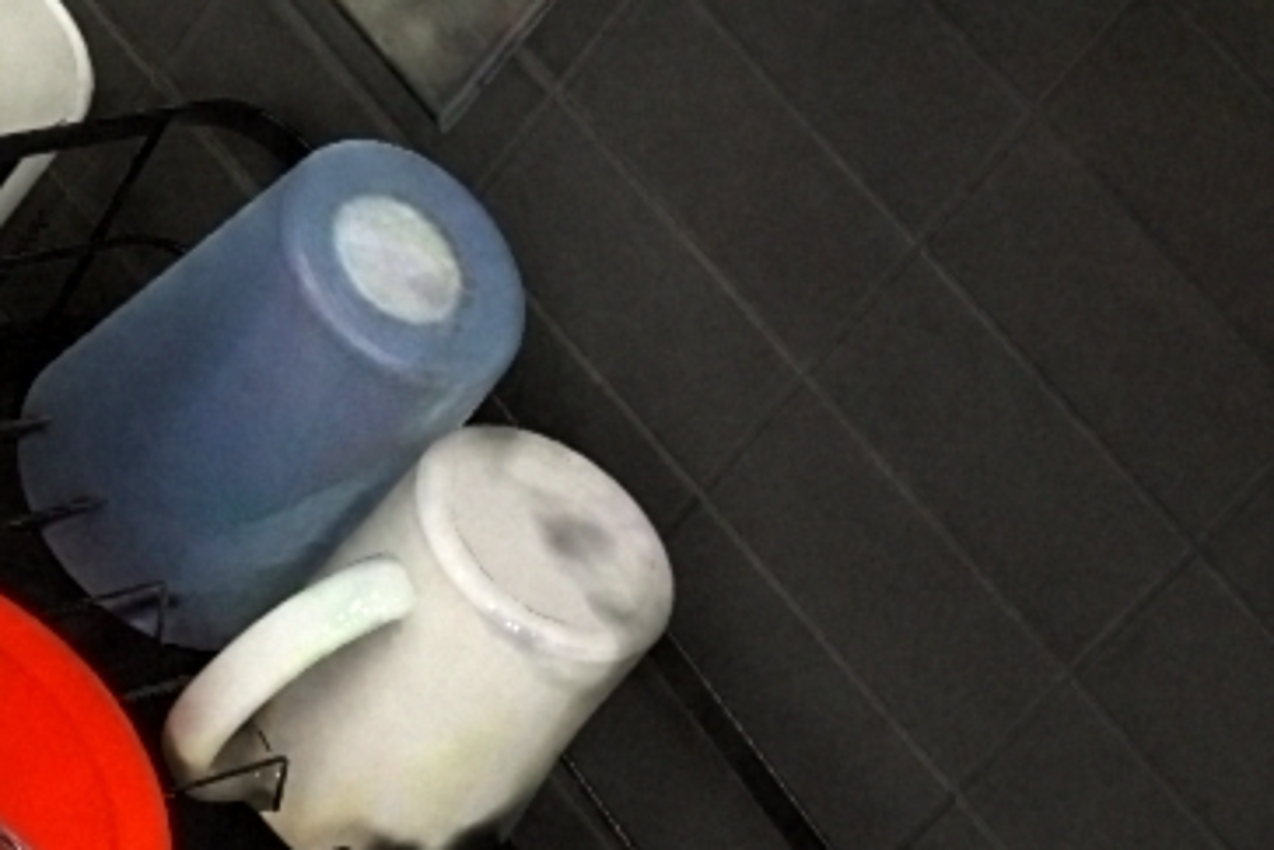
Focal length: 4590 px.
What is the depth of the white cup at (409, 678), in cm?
114.5
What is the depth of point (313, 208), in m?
1.12
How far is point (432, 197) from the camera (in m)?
1.14
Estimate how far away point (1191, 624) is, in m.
1.09
